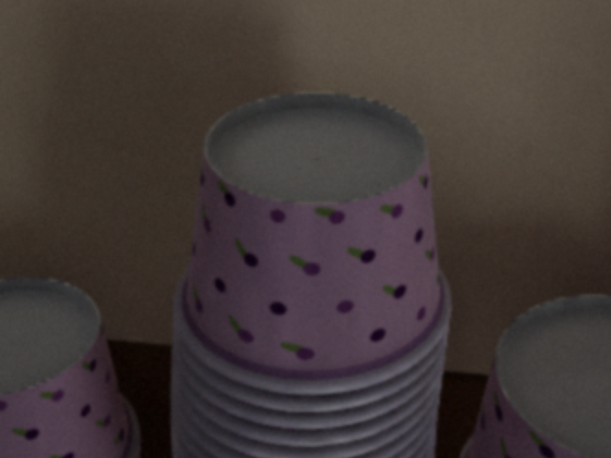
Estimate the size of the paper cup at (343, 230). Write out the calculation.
True span ≈ 7.8 cm
Edges: (193, 230), (433, 230)
Apparent span = 433 - 193 = 240 px
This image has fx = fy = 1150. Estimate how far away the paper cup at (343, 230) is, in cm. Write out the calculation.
Distance from the camera = focal length × true span / apparent span = 1150 × 7.8 / 240 = 37.4 cm
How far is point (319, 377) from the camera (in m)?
0.367
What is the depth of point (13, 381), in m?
0.441
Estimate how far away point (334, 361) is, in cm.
36.7
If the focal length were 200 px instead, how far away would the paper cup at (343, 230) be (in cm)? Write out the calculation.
Distance from the camera = focal length × true span / apparent span = 200 × 7.8 / 240 = 6.5 cm
